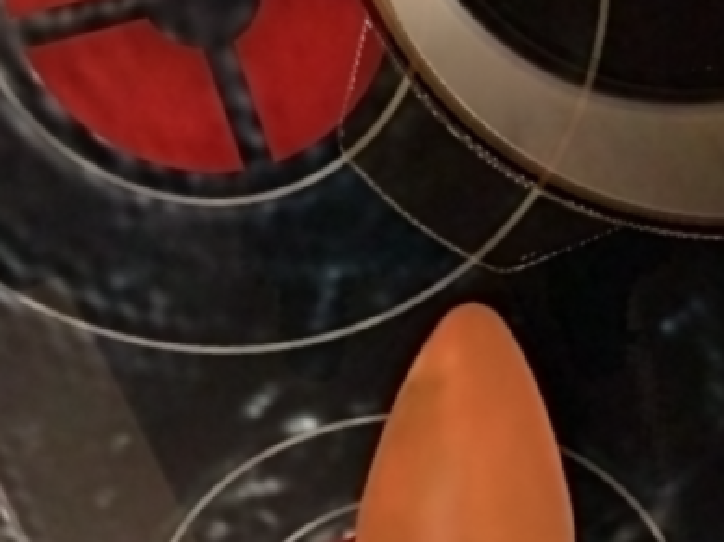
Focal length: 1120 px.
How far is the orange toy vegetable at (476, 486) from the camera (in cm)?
15.4
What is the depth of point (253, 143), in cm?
15.4
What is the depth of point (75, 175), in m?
0.156
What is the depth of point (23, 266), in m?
0.162
